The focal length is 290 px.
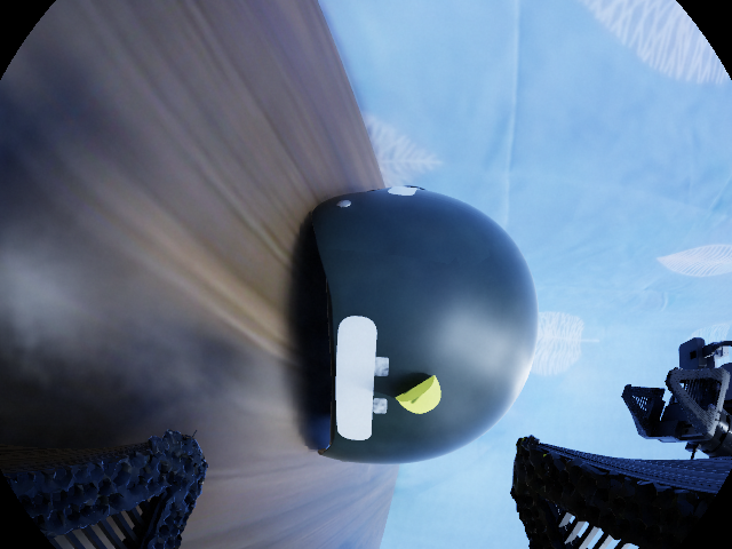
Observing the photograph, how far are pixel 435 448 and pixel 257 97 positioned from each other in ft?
0.66

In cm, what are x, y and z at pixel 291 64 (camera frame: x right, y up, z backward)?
(-4.3, 12.0, -12.8)

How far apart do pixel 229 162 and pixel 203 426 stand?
0.11 m

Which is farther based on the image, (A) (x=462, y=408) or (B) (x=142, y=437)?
(A) (x=462, y=408)

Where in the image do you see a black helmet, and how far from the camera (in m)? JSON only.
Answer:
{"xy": [450, 372], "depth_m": 0.118}

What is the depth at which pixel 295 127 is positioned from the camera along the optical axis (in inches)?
5.59

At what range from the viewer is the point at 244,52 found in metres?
0.09

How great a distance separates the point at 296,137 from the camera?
14.4cm

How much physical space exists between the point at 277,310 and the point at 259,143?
8.2cm

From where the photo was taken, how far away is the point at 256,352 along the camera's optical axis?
0.403 ft

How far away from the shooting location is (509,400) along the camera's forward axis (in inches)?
5.67

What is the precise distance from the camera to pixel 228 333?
0.11 metres

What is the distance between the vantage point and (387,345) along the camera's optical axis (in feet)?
0.39

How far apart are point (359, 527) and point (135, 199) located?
0.42m

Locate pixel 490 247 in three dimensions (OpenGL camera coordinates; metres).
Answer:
(0.068, 0.015, -0.145)

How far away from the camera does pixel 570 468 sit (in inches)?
1.53

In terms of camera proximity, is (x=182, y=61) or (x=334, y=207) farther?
(x=334, y=207)
